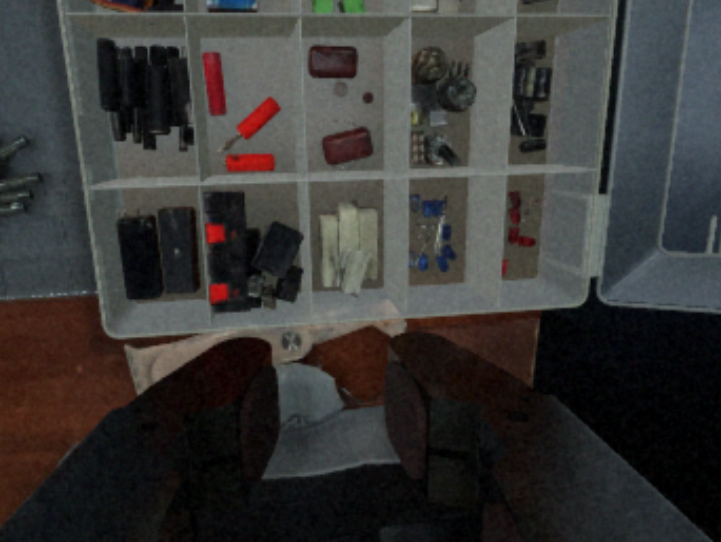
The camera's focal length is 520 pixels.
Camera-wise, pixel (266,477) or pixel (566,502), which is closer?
Between pixel (266,477) and pixel (566,502), the one more in the foreground is pixel (566,502).
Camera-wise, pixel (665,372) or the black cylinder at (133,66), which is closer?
Between pixel (665,372) and the black cylinder at (133,66), the one more in the foreground is the black cylinder at (133,66).
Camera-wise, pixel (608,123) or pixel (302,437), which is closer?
Between pixel (608,123) and pixel (302,437), the one more in the foreground is pixel (302,437).
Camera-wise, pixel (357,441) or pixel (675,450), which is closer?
Between pixel (357,441) and pixel (675,450), the one more in the foreground is pixel (357,441).
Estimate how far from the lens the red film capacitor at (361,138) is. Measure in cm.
The red film capacitor at (361,138) has a depth from the camera of 25.0cm.
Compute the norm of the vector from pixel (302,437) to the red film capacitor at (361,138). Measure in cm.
The red film capacitor at (361,138) lies at a distance from pixel (302,437) of about 15.7cm.
